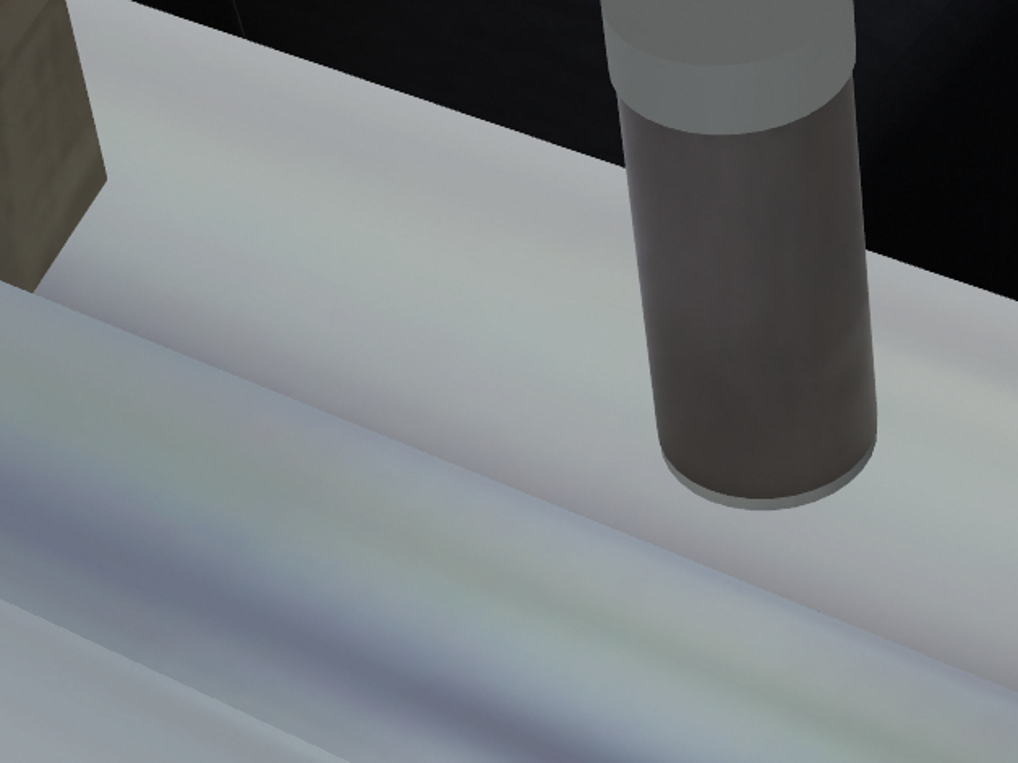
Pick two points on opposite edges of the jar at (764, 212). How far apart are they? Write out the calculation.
Real size ≈ 4.5 cm
Edge pixels: (632, 221), (862, 206)
Size in pixels = sqrt((862 - 632)^2 + (221 - 206)^2) = 230 px
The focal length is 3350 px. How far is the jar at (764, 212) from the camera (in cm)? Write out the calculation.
Distance from the camera = focal length * real size / size in pixels = 3350 * 4.5 / 230 = 65.5 cm
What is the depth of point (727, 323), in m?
0.655
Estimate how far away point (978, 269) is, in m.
1.682
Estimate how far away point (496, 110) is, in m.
1.553
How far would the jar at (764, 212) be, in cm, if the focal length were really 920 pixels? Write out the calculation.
Distance from the camera = focal length * real size / size in pixels = 920 * 4.5 / 230 = 18.0 cm
